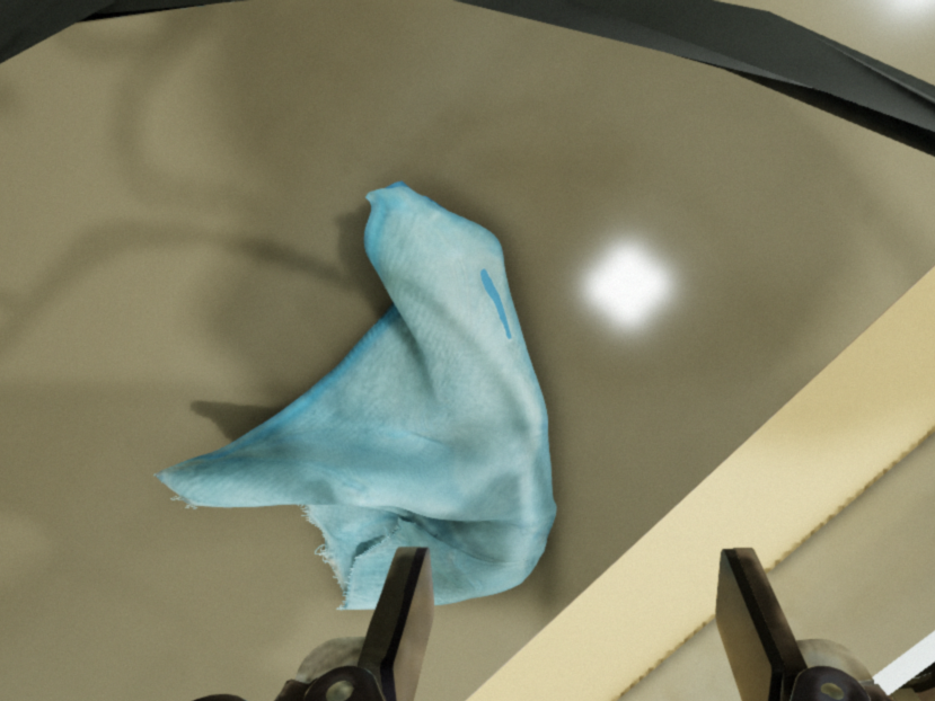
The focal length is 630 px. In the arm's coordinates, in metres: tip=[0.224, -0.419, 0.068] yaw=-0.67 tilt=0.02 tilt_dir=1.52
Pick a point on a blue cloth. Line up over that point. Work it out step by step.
Blue cloth: pixel (422, 388)
Going straight down, the gripper lands at: (566, 387)
Gap right in the image ≈ -0.057 m
Gap up in the image ≈ 0.006 m
Image right, in the arm's axes = (cos(yaw), sin(yaw)) = (cos(-0.67), sin(-0.67)) = (0.784, -0.621)
Image up, in the arm's axes = (-sin(yaw), cos(yaw)) = (0.621, 0.784)
Move = gap right × image right + gap up × image up = -0.057 × (0.784, -0.621) + 0.006 × (0.621, 0.784) = (-0.041, 0.040) m
Target = tip + move = (0.224, -0.419) + (-0.041, 0.040) = (0.183, -0.379) m
Distance to move = √((-0.041)² + 0.040²) = 0.057 m
Lined up before moving (within 0.02 m)? 0.057 ≥ 0.02, so no
